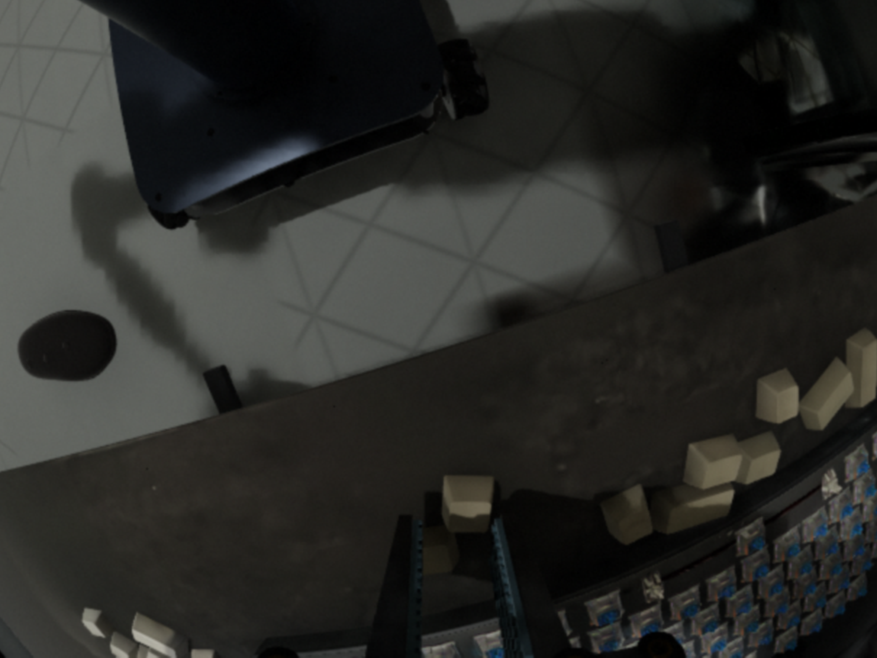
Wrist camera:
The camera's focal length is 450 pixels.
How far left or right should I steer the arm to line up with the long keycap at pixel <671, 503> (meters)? 0.087 right
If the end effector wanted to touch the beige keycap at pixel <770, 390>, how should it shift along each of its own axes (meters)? 0.129 right; 0.046 up; 0.014 forward
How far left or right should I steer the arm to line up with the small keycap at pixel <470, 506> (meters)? 0.005 right
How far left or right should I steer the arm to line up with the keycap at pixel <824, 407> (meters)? 0.167 right
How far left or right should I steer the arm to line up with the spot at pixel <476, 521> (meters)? 0.007 right
